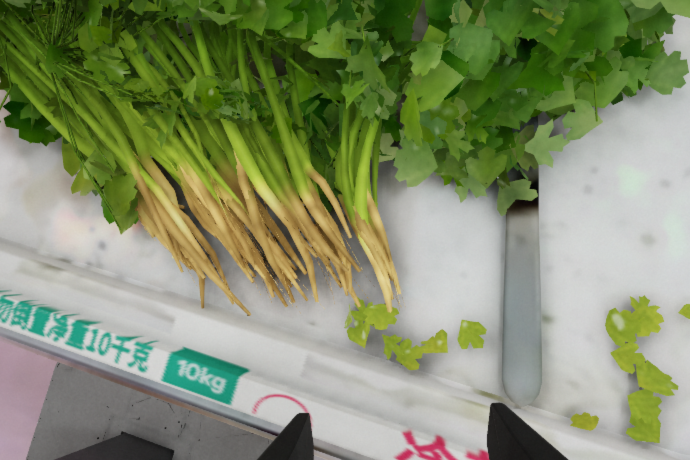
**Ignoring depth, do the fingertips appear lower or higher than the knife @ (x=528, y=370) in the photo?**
lower

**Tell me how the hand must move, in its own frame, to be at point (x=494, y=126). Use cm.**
4.9 centimeters to the right; 5.4 centimeters up; 13.4 centimeters forward

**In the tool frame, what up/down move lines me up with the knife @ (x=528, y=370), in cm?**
4.8 centimeters down

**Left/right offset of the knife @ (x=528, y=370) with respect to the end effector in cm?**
6.5 centimeters to the right

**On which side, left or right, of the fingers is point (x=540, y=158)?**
right

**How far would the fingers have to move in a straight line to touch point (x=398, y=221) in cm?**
~13.7 centimeters

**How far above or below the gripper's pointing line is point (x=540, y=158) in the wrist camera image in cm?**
4.1 centimeters up

